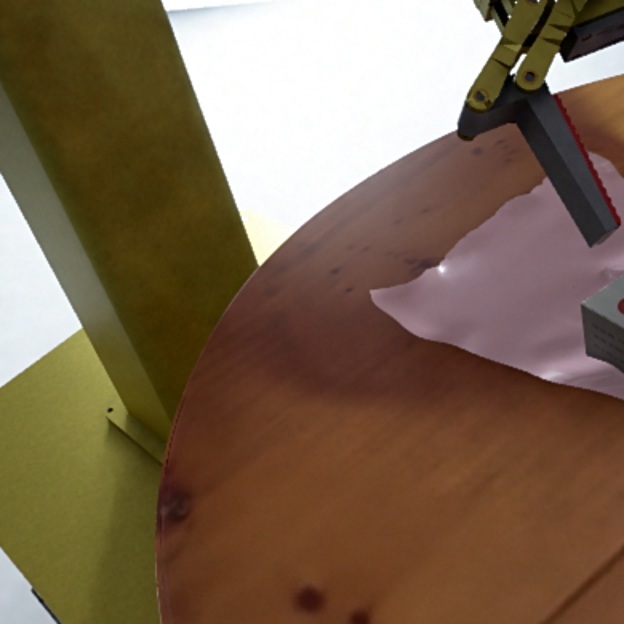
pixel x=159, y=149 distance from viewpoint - 0.738 m
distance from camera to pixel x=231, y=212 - 0.810 m
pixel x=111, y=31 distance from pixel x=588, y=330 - 0.393 m
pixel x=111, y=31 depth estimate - 0.674 m
